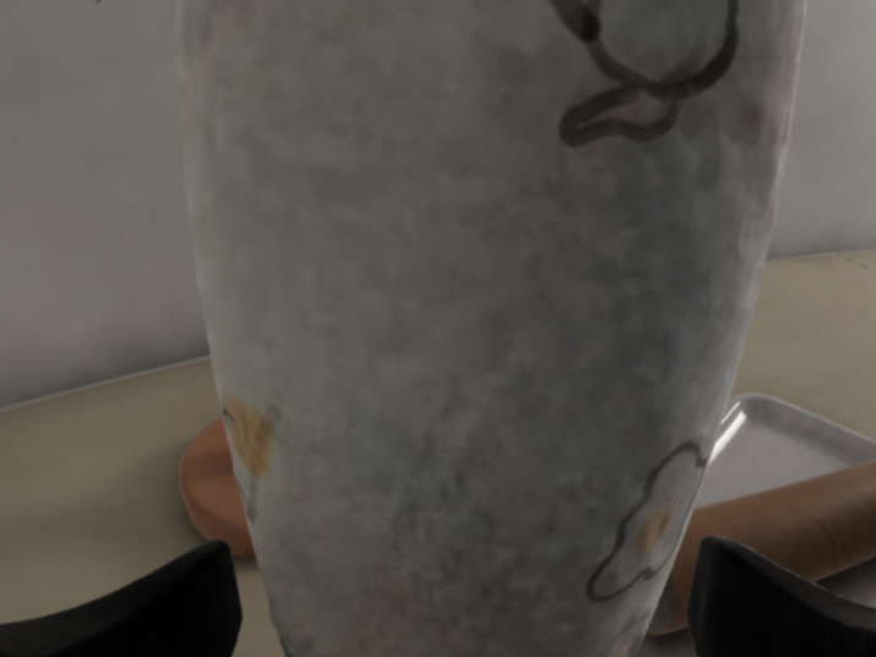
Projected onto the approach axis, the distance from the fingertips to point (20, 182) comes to 25.0 cm.
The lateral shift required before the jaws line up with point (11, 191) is 32.1 cm left.
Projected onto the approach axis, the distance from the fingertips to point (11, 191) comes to 24.8 cm.
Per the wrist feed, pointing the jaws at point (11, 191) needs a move up.
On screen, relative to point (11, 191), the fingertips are lower.
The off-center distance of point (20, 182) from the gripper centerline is 31.4 cm left.
